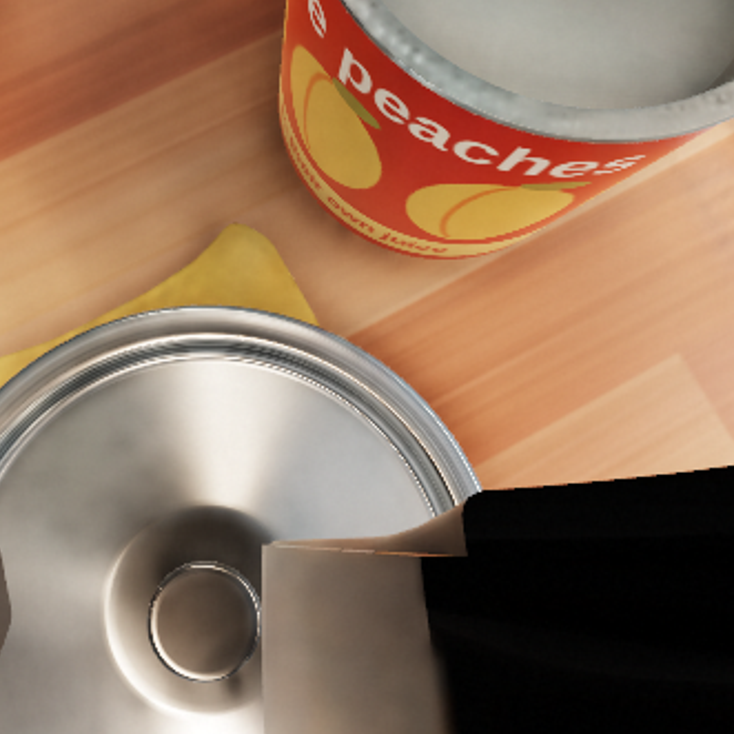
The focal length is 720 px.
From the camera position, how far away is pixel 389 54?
0.247 ft

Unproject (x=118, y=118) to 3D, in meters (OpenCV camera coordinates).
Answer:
(-0.046, -0.046, 0.126)

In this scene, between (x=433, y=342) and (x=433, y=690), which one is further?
(x=433, y=342)

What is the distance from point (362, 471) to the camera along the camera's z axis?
0.400 feet

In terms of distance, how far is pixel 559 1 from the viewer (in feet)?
0.299

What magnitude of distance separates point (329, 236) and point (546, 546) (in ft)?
0.335

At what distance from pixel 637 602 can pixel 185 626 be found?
85mm

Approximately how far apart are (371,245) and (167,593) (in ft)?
0.227

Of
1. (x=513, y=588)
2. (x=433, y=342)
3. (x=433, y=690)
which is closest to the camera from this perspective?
(x=433, y=690)

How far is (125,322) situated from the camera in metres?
0.115

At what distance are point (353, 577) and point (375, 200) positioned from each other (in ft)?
0.306

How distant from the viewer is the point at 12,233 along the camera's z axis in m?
0.120

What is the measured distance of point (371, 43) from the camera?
77 mm

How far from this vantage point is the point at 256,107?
131mm

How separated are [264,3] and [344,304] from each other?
6.1 centimetres

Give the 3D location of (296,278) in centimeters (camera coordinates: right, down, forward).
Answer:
(-1.3, -1.6, 12.9)

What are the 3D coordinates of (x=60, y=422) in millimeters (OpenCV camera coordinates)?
(-51, 9, 113)

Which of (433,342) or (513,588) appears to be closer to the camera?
(513,588)

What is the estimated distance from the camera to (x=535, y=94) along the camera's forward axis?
8.9 centimetres

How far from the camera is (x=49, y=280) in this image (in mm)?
120

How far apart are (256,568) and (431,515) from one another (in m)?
0.030

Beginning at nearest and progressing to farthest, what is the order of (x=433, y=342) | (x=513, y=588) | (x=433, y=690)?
1. (x=433, y=690)
2. (x=513, y=588)
3. (x=433, y=342)
